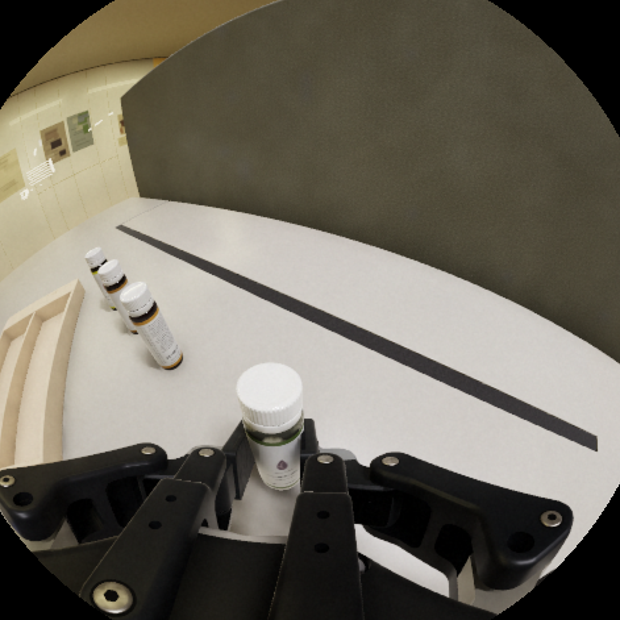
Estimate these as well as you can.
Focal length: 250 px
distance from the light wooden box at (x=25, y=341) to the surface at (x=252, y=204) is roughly 17.3 inches
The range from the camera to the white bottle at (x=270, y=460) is 3.5 inches.
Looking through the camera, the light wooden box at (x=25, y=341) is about 6.5 inches away.
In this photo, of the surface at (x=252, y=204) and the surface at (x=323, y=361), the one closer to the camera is the surface at (x=323, y=361).
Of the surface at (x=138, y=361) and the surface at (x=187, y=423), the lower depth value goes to the surface at (x=187, y=423).
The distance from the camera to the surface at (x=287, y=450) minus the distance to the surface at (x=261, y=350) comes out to -4.7 inches.
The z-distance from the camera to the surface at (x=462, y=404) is 6.4 inches.
